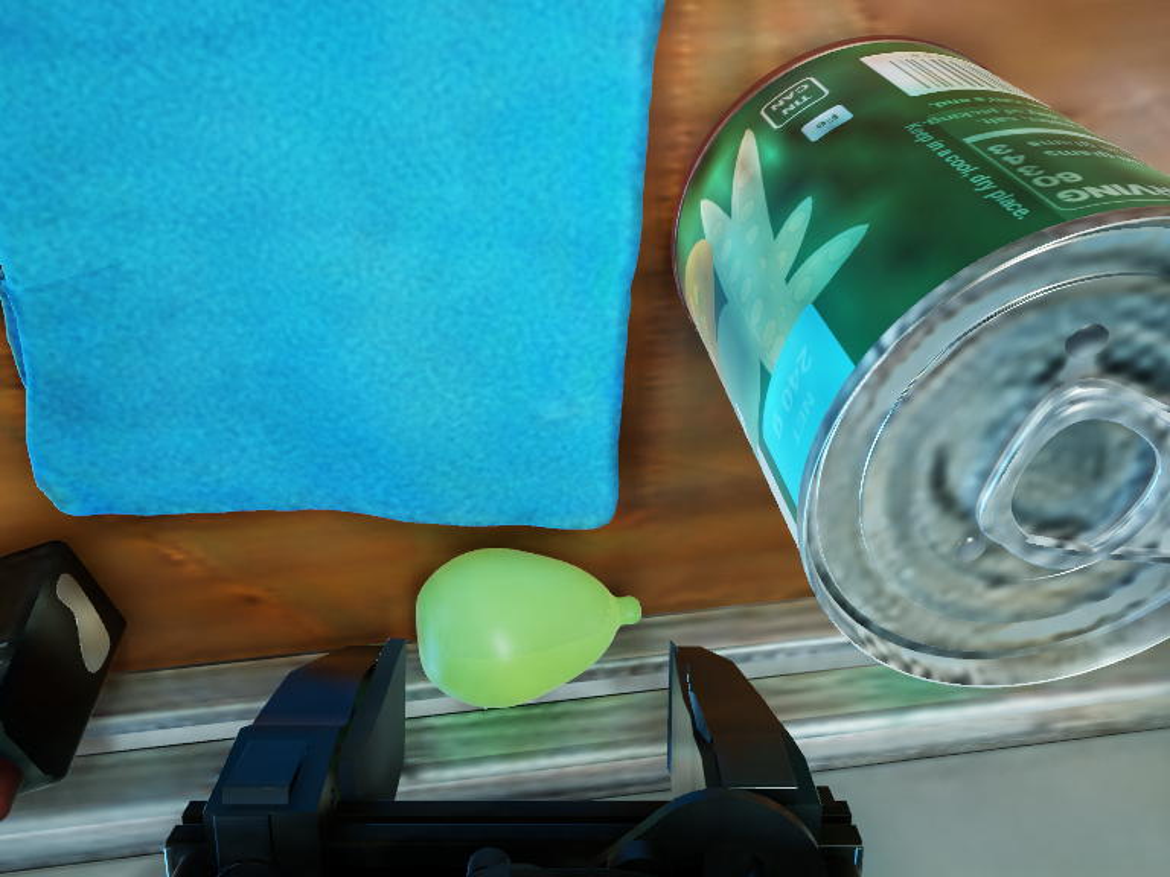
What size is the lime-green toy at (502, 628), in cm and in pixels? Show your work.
True size ≈ 4.0 cm
Endpoints: (416, 628), (618, 628)
Apparent size = 618 − 416 = 202 px
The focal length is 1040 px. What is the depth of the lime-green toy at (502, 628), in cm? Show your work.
Distance = focal length × true size ÷ apparent size = 1040 × 4.0 ÷ 202 = 20.6 cm
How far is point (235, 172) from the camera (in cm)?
16.3
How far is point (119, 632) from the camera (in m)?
0.213
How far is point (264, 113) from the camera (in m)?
0.159
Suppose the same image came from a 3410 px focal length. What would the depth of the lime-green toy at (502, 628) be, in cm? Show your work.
Distance = focal length × true size ÷ apparent size = 3410 × 4.0 ÷ 202 = 67.5 cm
